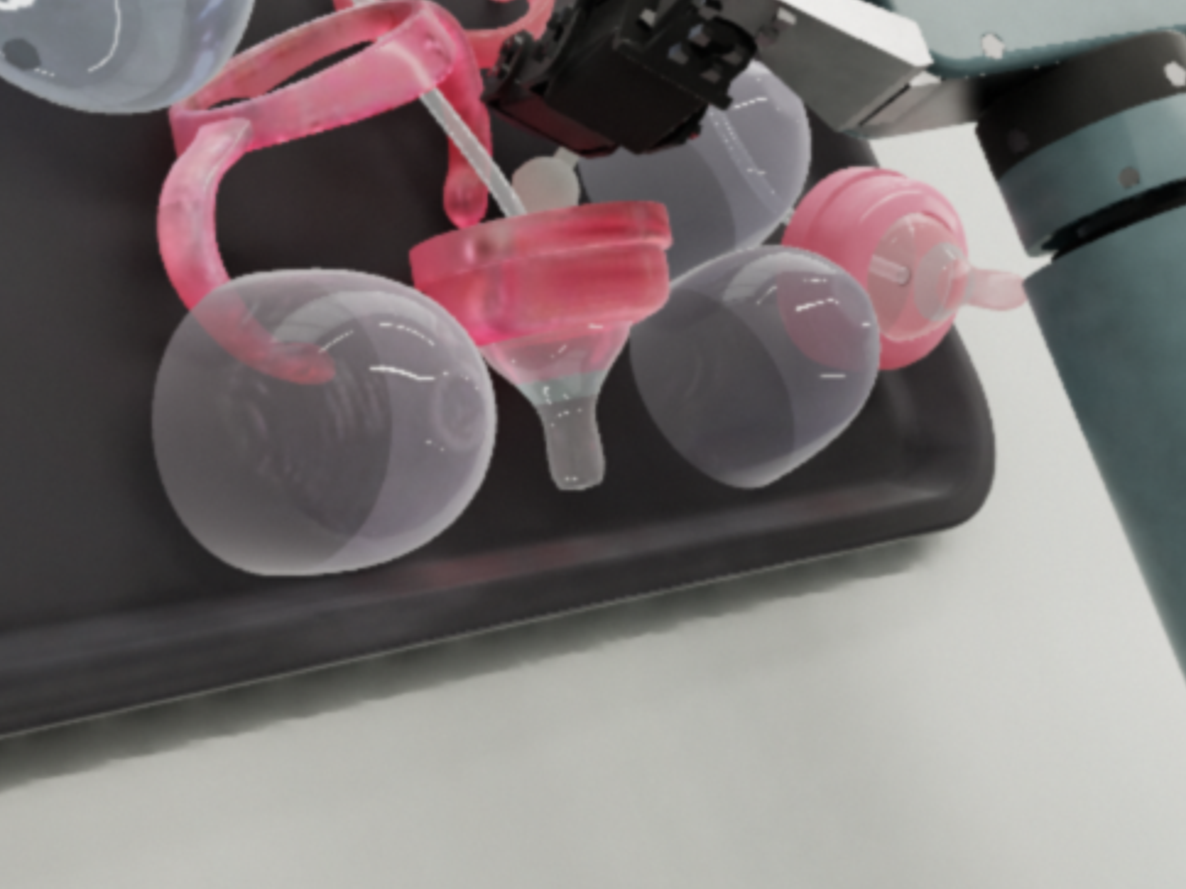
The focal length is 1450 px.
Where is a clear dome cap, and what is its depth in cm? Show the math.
Pixel: (275, 420)
Endpoints: (151, 422), (494, 422)
Size in pixels = 494 − 151 = 343 px
Real size ≈ 6.3 cm
Distance from the camera = focal length × real size ÷ size in pixels = 1450 × 6.3 ÷ 343 = 26.6 cm
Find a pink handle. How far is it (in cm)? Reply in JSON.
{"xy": [368, 86], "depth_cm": 29.1}
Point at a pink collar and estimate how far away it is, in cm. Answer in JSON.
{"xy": [547, 304], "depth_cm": 30.7}
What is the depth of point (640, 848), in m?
0.317
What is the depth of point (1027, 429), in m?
0.493
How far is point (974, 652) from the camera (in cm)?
41.9
